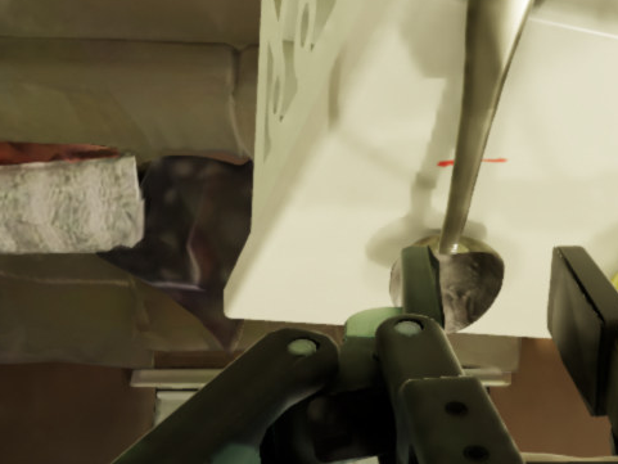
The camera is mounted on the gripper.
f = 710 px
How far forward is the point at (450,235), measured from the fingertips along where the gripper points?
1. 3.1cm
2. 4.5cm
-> 2
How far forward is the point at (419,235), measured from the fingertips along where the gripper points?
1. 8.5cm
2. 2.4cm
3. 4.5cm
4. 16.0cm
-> 1
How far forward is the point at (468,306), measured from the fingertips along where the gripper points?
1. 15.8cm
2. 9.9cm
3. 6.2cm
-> 2
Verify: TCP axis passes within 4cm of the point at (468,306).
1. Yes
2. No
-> 2
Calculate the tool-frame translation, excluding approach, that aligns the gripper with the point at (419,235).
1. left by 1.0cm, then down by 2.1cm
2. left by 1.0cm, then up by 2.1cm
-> 1
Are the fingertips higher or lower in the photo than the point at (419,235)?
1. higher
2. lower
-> 2
